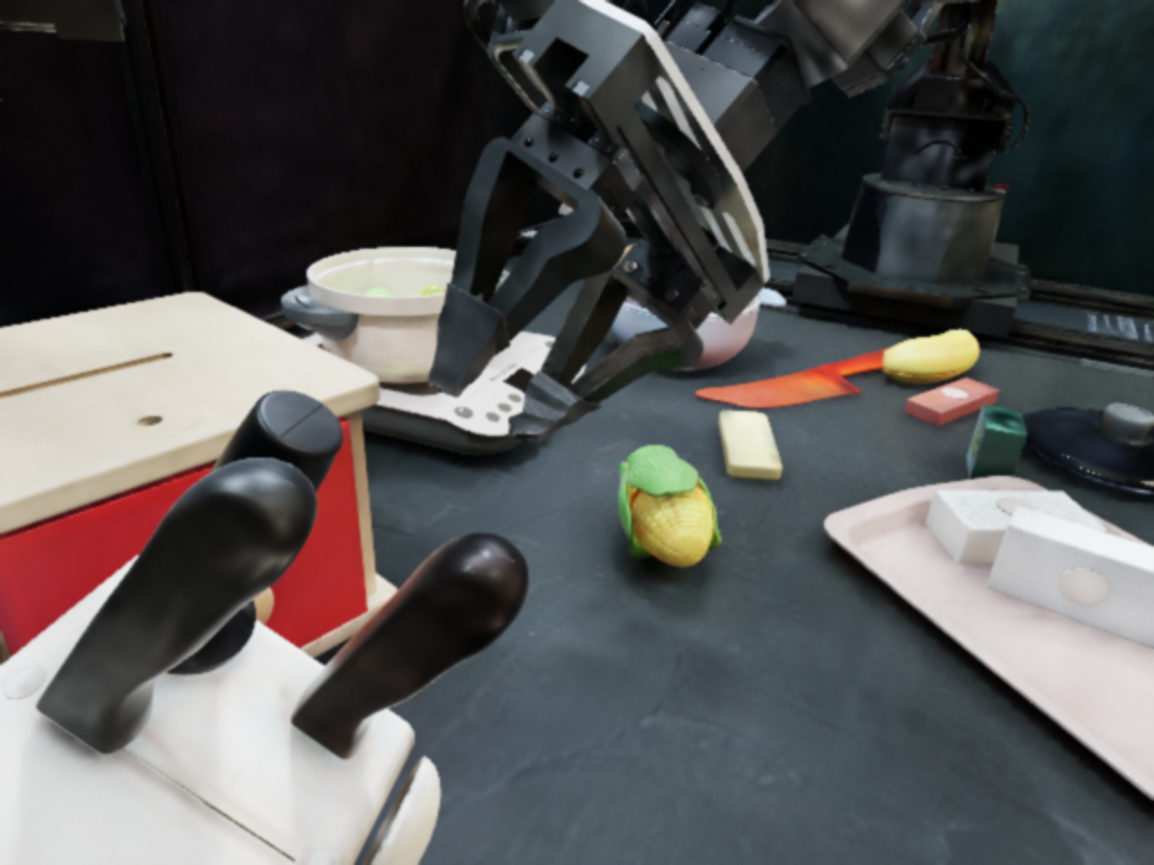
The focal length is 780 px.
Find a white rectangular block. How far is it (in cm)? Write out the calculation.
Position in the image: (1104, 568)
Endpoints: (1069, 618), (1099, 531)
Span in pixels = sqrt((1099 - 1069)**2 + (618 - 531)**2) = 92 px
Real span ~ 4.1 cm
Distance from the camera = focal length * real span / span in pixels = 780 * 4.1 / 92 = 34.8 cm
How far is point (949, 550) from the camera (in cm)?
39.6
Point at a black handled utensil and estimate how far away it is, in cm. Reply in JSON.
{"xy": [91, 701], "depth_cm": 11.6}
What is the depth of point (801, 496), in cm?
44.7
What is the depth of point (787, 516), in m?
0.428
